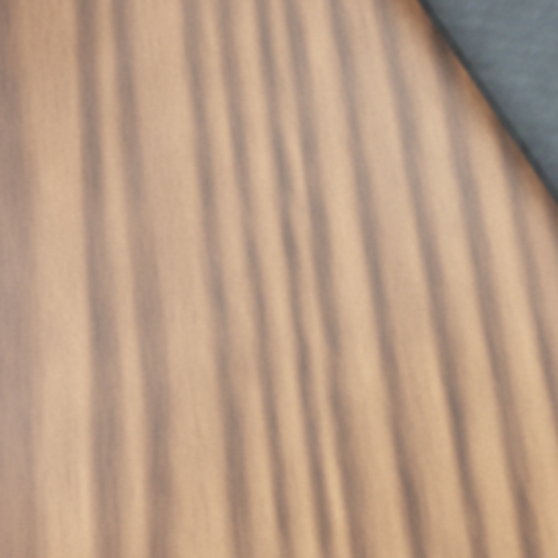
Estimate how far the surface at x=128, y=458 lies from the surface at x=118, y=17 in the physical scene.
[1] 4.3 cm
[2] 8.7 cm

[2]

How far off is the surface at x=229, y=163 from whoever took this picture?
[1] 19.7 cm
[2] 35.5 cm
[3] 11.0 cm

[1]

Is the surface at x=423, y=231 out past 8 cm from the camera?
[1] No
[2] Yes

[2]

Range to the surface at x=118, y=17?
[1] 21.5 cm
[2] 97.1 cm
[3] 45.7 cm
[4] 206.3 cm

[1]

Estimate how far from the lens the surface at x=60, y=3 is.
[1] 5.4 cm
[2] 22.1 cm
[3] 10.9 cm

[2]

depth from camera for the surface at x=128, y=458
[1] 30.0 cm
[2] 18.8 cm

[2]

